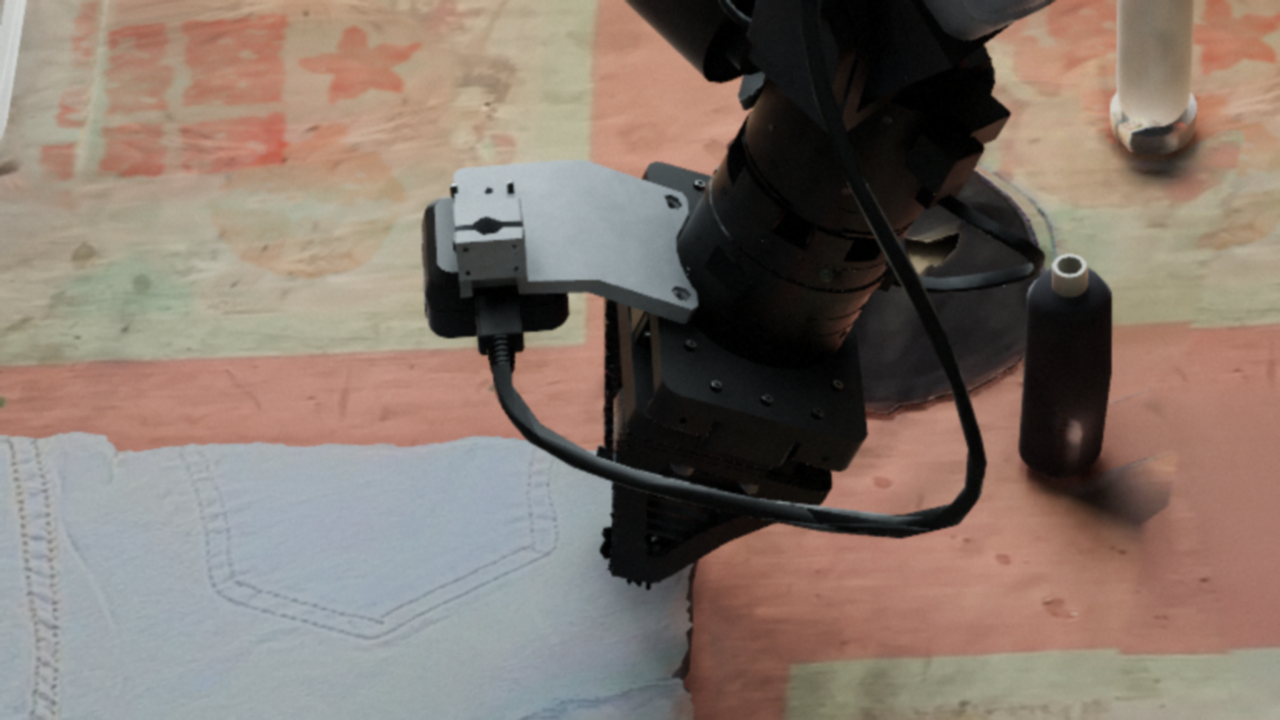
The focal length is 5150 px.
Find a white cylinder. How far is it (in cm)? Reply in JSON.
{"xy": [1167, 34], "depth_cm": 167.9}
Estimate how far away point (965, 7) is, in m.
1.353
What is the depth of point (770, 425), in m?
1.488
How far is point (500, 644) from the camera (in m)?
1.572
